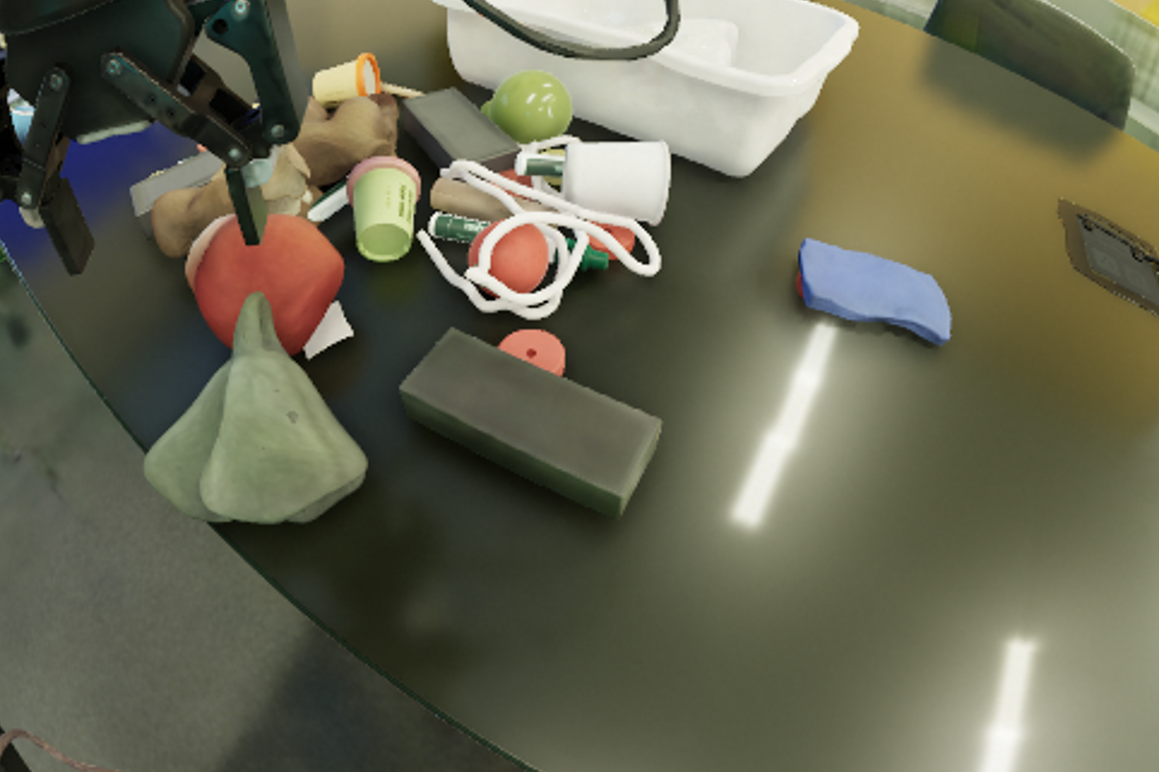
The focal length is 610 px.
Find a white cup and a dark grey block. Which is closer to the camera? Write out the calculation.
White cup: at (619, 191), depth ≈ 39.3 cm
Dark grey block: at (537, 414), depth ≈ 28.1 cm
Depths: 28.1 < 39.3
Closer to the camera: dark grey block
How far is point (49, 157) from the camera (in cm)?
14.3
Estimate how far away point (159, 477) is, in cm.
22.8
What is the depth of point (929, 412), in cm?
34.6
